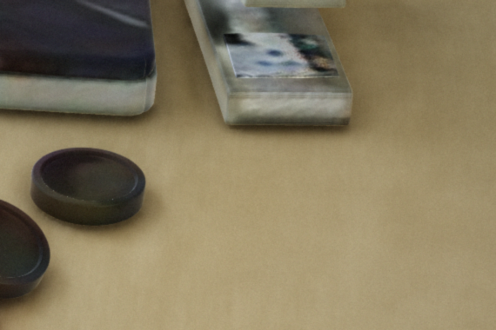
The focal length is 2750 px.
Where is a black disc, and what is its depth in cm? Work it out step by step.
Pixel: (77, 194)
Edges: (30, 180), (144, 192)
Size in pixels = √((144 - 30)² + (192 - 180)²) = 115 px
Real size ≈ 3.2 cm
Depth = focal length × real size / size in pixels = 2750 × 3.2 / 115 = 76.5 cm
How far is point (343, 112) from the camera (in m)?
0.810
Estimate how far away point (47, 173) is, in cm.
76.6
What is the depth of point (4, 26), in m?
0.806
